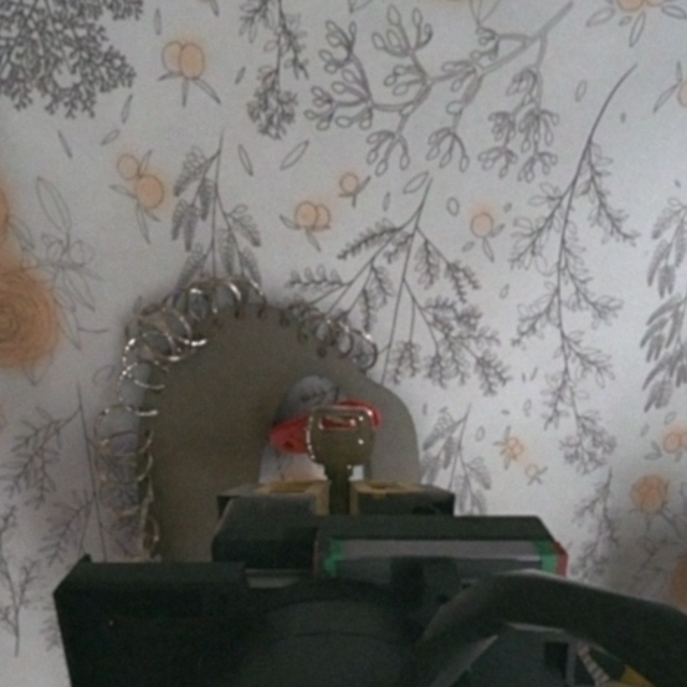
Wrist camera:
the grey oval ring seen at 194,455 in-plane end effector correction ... left 2.4 inches / up 0.2 inches
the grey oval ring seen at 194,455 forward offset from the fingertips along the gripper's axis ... 1.0 inches
